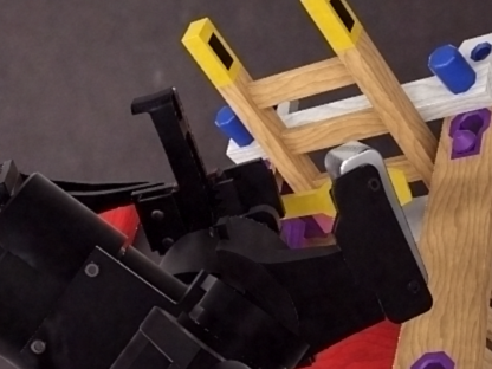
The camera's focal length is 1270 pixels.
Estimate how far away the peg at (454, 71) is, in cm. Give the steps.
True size ≈ 2.8 cm
Endpoints: (436, 49), (469, 89)
Size in pixels = √((469 − 436)² + (89 − 49)²) = 52 px
Depth = focal length × true size ÷ size in pixels = 1270 × 2.8 ÷ 52 = 68.4 cm
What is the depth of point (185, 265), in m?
0.49
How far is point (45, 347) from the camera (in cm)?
41.8
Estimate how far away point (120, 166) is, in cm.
107.4
